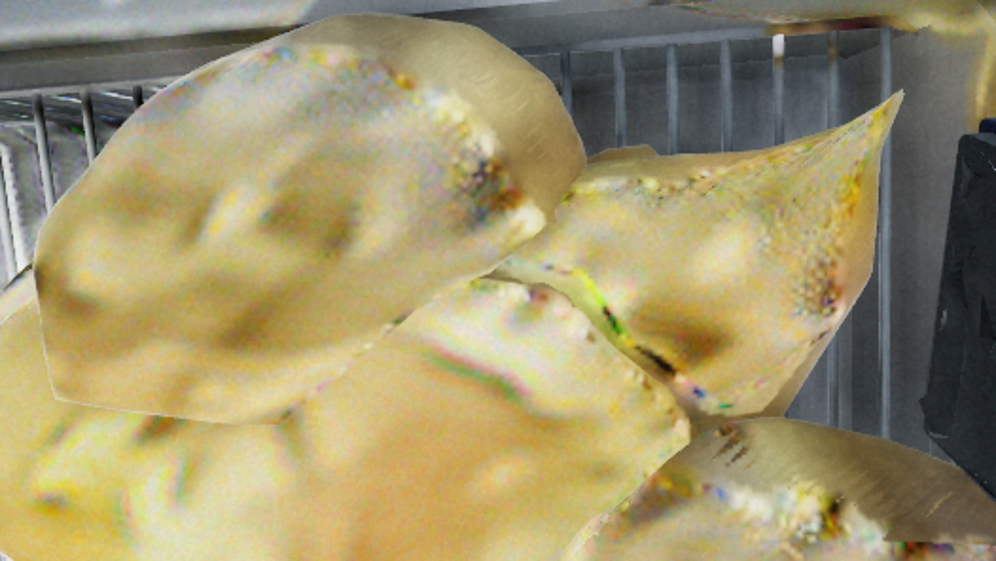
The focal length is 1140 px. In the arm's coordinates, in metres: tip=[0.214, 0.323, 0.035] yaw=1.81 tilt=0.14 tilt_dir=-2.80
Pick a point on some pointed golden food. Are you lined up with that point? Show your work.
Pointed golden food: pixel (699, 275)
Spot straight below the gripper: (394, 184)
Error right in the image ~ 0.049 m
Error up in the image ~ -0.018 m
Image right, in the arm's axes = (cos(yaw), sin(yaw)) = (cos(1.81), sin(1.81)) = (-0.237, 0.972)
Image up, in the arm's axes = (-sin(yaw), cos(yaw)) = (-0.972, -0.237)
Move = error right * image right + error up * image up = 0.049 * (-0.237, 0.972) + (-0.018) * (-0.972, -0.237) = (0.006, 0.052) m
New position = tip + move = (0.214, 0.323) + (0.006, 0.052) = (0.220, 0.375) m
Length of the move = sqrt(0.006**2 + 0.052**2) = 0.052 m
Lined up (within 0.02 m)? 0.052 >= 0.02, so no
